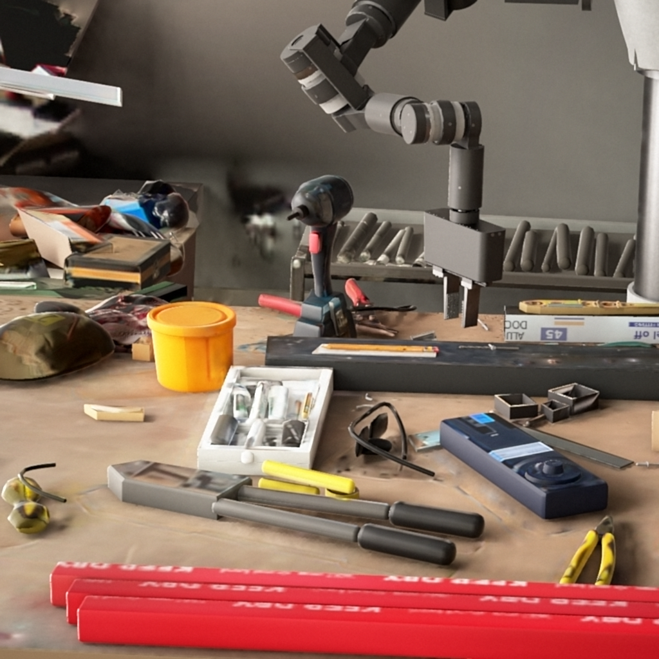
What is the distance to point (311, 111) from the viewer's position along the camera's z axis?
186.91 inches

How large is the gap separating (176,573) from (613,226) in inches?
89.07

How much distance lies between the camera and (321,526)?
2.674 metres

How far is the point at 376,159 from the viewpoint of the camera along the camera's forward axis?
15.613 feet

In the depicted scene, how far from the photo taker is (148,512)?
276.8 centimetres

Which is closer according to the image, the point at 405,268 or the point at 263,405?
the point at 263,405

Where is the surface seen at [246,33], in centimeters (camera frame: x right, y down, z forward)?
(-17.4, -61.8, 471.7)

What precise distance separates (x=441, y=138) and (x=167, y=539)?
0.759 m

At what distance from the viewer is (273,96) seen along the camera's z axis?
4749 mm

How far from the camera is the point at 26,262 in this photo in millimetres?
4148

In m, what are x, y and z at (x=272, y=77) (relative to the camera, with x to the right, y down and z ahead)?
(-0.120, -0.529, 4.738)

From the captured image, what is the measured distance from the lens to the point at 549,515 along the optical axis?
2.741m

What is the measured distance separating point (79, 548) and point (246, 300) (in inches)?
88.17

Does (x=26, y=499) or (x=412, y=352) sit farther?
(x=412, y=352)

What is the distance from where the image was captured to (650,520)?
2751 millimetres

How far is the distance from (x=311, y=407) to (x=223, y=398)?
125mm
